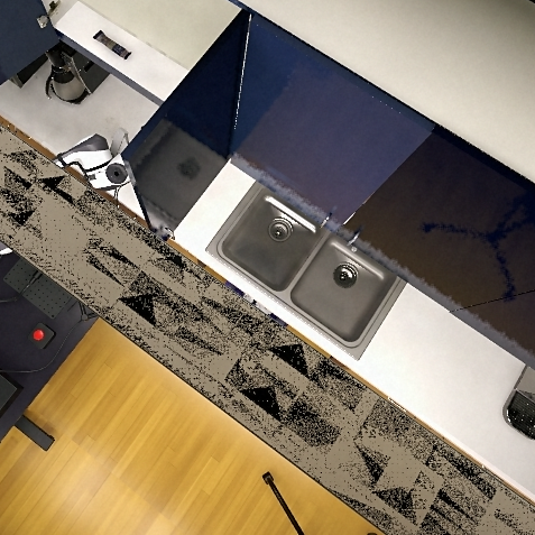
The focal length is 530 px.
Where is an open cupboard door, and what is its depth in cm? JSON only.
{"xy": [1, 21], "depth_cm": 180.4}
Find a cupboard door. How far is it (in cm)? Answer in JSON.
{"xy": [497, 238], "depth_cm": 125.5}
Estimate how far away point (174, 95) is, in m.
1.11
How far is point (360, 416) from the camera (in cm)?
60.6
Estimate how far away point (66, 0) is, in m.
2.00
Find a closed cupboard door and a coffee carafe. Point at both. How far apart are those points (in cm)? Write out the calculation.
Closed cupboard door: pixel (356, 144), depth ≈ 130.5 cm
Coffee carafe: pixel (63, 89), depth ≈ 255.4 cm
Offset across the image ≈ 113.8 cm
Depth offset = 255.4 - 130.5 = 124.9 cm
Distance = √(offset across the image² + depth offset²) = √(113.8² + 124.9²) = 169.0 cm
